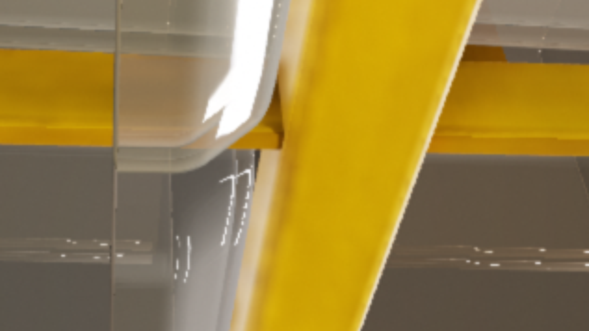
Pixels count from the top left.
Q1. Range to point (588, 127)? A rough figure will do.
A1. Approx. 9 centimeters.

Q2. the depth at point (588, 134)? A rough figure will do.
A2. Approx. 9 centimeters.

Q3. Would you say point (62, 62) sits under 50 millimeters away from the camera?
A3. Nope.

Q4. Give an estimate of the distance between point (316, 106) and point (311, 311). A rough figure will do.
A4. Approx. 3 centimeters.

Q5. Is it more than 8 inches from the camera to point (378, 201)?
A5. Nope.

